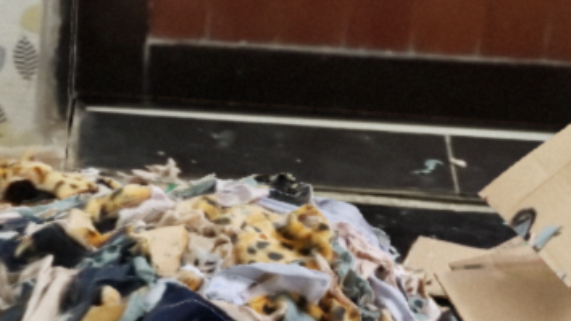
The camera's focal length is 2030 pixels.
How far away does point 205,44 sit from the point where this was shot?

Approximately 2.41 m.

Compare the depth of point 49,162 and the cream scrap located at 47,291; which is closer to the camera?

The cream scrap located at 47,291, it seems.

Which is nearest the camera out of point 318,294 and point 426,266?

Point 318,294 is closer.

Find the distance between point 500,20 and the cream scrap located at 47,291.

I'd say 0.83 m.

